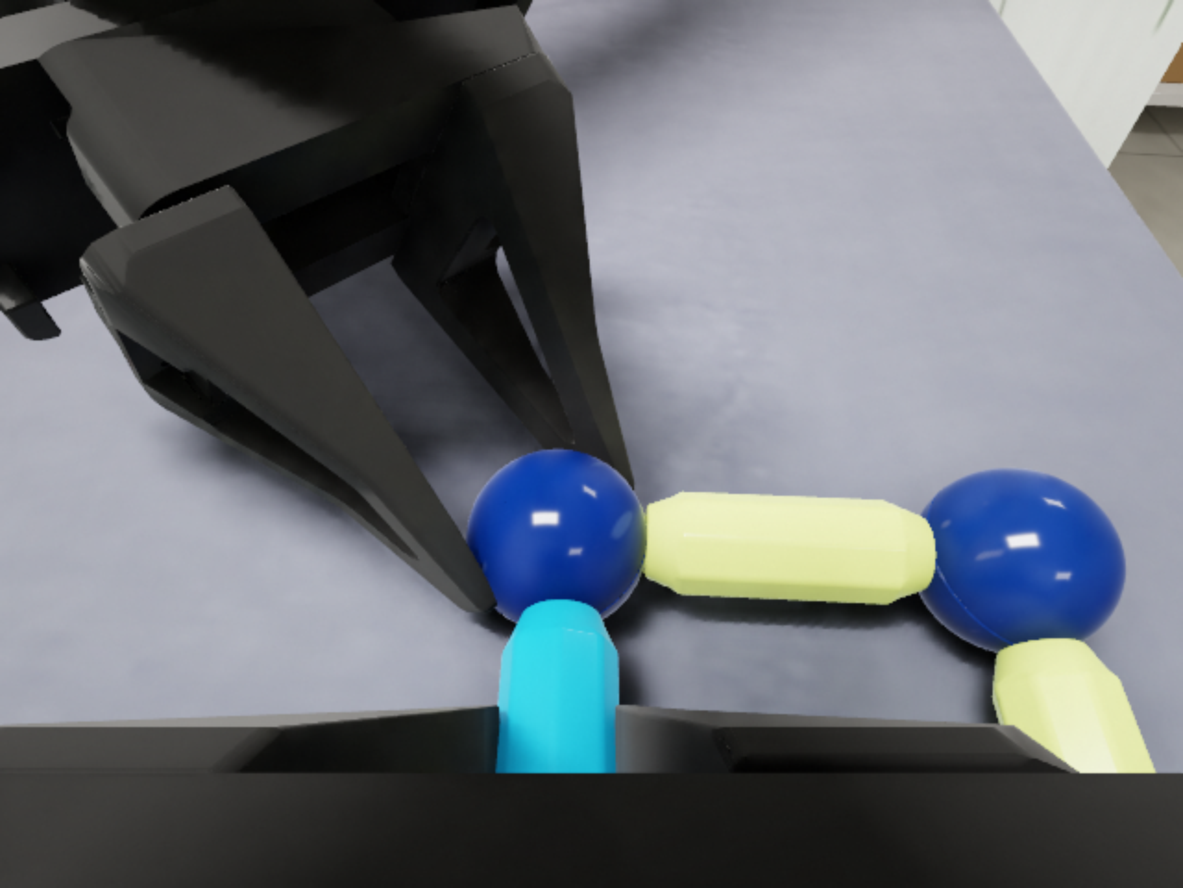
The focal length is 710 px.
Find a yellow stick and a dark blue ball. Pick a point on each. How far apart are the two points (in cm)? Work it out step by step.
Yellow stick: at (793, 530), depth ≈ 12.5 cm
Dark blue ball: at (982, 585), depth ≈ 12.0 cm
Gap in the image plane ≈ 3.2 cm
Depth gap = 12.5 - 12.0 = 0.5 cm
Total distance = sqrt(gap in the image plane^2 + depth gap^2) = sqrt(3.2^2 + 0.5^2) = 3.2 cm
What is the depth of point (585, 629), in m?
0.113
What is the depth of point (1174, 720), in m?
0.130
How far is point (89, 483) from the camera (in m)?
0.166
